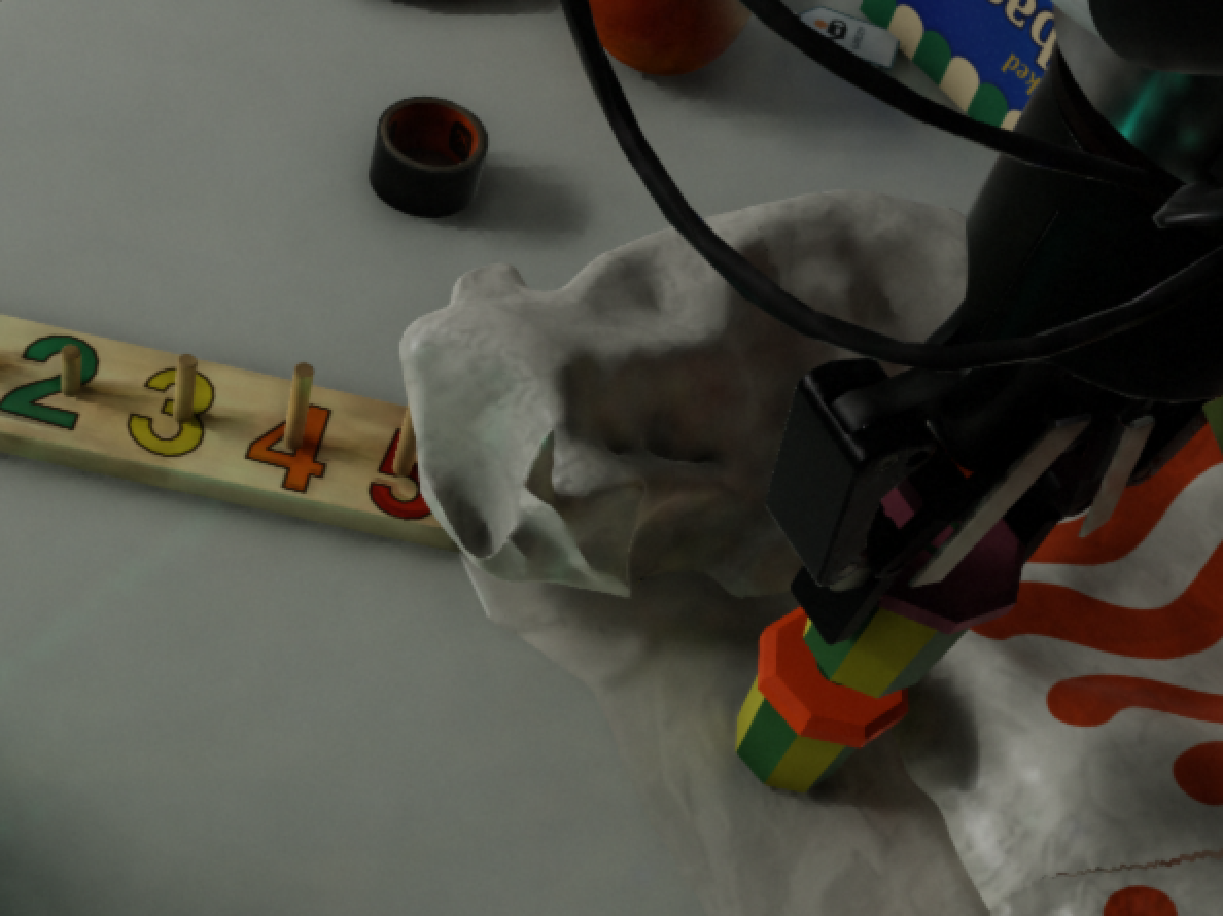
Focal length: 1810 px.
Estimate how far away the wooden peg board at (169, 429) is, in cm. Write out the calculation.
True size: about 4.9 cm
Edge pixels: (157, 485), (186, 354)
Apparent size = sqrt((186 - 157)^2 + (485 - 354)^2) = 134 px
Depth = focal length * true size / apparent size = 1810 * 4.9 / 134 = 66.2 cm
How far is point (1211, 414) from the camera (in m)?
0.326
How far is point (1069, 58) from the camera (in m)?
0.351
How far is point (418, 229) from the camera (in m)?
0.748
